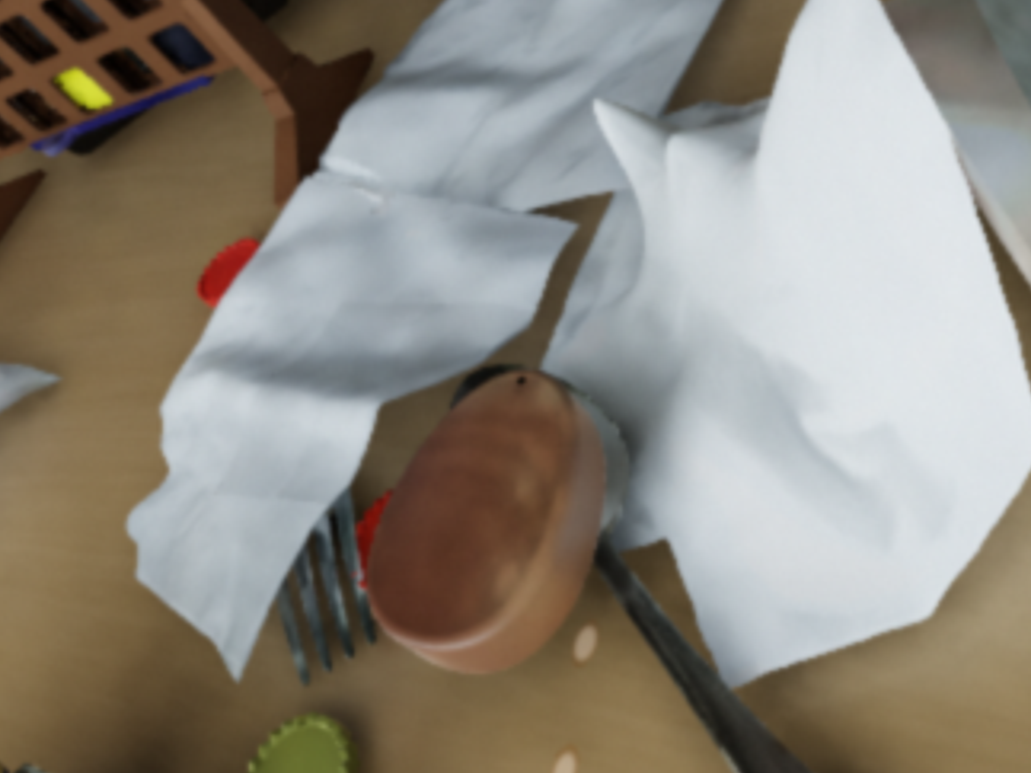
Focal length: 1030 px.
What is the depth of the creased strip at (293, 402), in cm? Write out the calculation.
True size ~ 15.9 cm
Endpoints: (146, 584), (457, 201)
Apparent size = sqrt((457 - 146)**2 + (584 - 201)**2) = 493 px
Distance from the camera = focal length * true size / apparent size = 1030 * 15.9 / 493 = 33.2 cm
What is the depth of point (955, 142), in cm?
24.3
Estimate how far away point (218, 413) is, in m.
0.349
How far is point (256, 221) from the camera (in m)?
0.452
